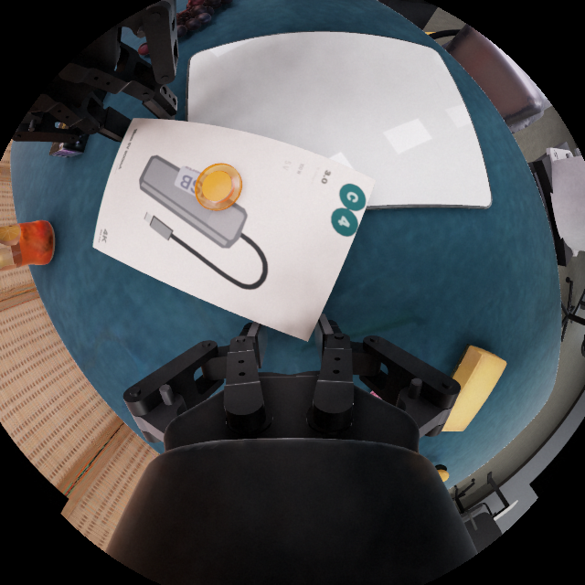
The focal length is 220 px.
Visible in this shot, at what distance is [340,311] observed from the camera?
0.610 ft

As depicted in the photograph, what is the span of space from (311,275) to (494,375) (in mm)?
254

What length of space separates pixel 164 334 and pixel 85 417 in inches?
20.82

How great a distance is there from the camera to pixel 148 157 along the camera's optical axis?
112mm

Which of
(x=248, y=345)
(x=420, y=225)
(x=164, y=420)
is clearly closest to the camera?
(x=164, y=420)

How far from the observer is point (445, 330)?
189 millimetres

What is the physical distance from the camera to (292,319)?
0.449 feet

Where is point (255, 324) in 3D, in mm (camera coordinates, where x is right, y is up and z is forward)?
(-23, -21, 138)

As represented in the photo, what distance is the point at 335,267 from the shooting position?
0.128 meters

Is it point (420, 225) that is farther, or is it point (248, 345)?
point (420, 225)

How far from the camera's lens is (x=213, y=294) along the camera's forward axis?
0.440 feet

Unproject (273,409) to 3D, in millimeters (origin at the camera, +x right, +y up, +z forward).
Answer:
(-6, -39, 66)

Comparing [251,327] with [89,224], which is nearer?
[251,327]

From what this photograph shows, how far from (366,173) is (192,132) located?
0.134m

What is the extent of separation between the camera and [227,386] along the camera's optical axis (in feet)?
0.215

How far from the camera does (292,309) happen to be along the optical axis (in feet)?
0.444

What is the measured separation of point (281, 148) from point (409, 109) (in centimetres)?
15.0
